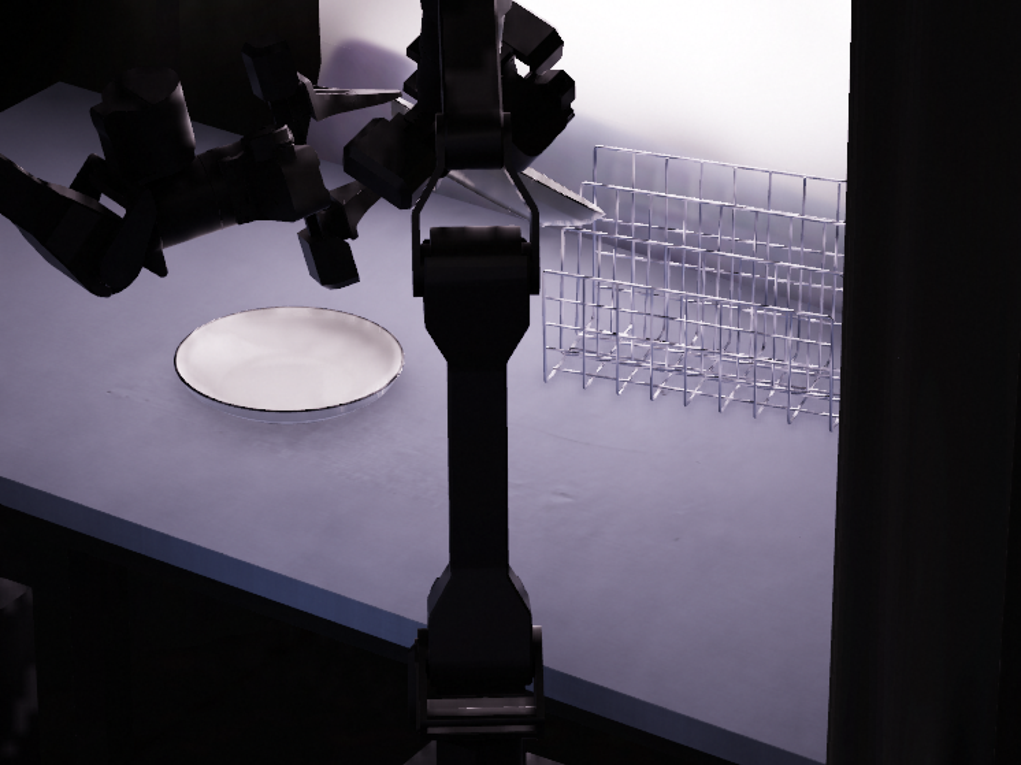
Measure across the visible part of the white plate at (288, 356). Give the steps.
Physical span ≈ 17.9 cm
Edges: (174, 365), (403, 365)
Apparent span = 403 − 174 = 229 px
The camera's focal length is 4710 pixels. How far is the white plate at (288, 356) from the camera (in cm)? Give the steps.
Depth = focal length × physical span / apparent span = 4710 × 17.9 / 229 = 368.2 cm
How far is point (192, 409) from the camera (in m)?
3.671
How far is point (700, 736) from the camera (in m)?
3.289
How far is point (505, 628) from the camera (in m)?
3.126
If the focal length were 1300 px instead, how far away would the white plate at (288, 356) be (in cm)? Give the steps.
Depth = focal length × physical span / apparent span = 1300 × 17.9 / 229 = 101.6 cm
